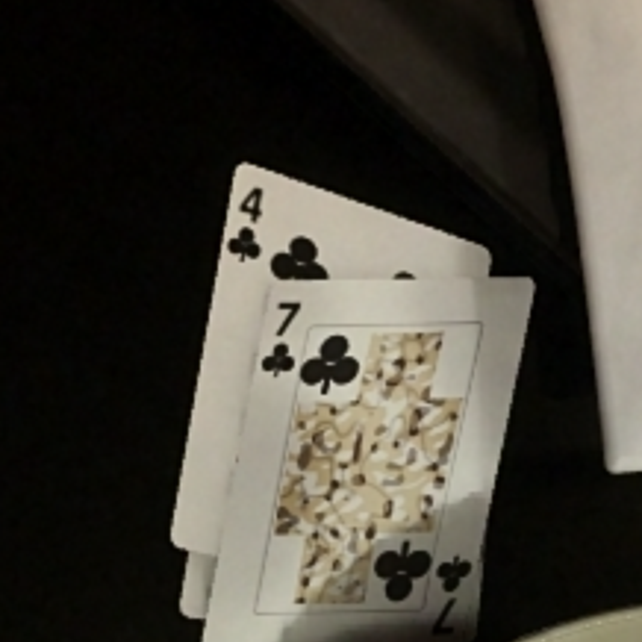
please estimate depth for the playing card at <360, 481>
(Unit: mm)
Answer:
210 millimeters
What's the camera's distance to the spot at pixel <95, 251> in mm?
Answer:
235 millimeters
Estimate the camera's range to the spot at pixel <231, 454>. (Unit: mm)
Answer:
214 millimeters
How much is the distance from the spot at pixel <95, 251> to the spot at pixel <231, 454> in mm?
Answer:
58 millimeters
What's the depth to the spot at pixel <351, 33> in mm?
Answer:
219 millimeters
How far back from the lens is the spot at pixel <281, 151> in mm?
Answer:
240 millimeters
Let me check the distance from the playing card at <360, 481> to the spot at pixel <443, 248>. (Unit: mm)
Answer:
56 millimeters
